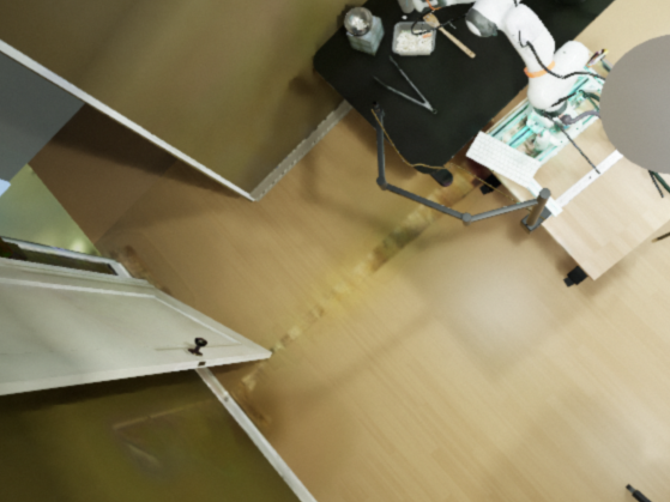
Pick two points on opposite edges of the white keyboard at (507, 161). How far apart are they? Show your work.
True size: about 27.8 cm
Opposite edges: (472, 143), (533, 174)
Size in pixels = sqrt((533 - 472)^2 + (174 - 143)^2) = 68 px
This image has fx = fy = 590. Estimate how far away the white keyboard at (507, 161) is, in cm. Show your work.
Distance from the camera = focal length * true size / size in pixels = 590 * 27.8 / 68 = 241.2 cm
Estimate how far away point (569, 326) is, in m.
3.037
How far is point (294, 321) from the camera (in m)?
3.338
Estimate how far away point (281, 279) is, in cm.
338.0
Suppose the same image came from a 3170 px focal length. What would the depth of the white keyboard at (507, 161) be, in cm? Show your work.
Distance from the camera = focal length * true size / size in pixels = 3170 * 27.8 / 68 = 1296.0 cm
